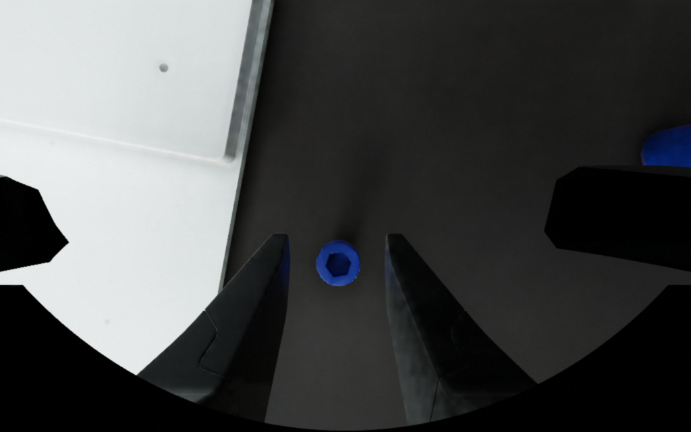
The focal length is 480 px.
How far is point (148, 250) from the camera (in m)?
0.160
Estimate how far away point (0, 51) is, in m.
0.144
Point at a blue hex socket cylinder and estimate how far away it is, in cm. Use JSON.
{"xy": [339, 270], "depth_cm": 14.2}
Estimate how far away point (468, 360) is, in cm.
8.2
